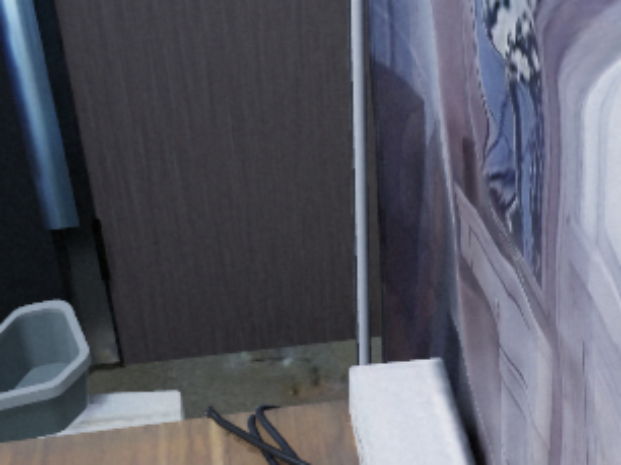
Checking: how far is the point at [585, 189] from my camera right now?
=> around 44.1 cm
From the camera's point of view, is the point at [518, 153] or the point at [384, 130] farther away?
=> the point at [384, 130]
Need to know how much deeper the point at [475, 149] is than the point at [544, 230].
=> around 15.5 cm
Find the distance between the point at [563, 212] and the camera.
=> around 47.3 cm
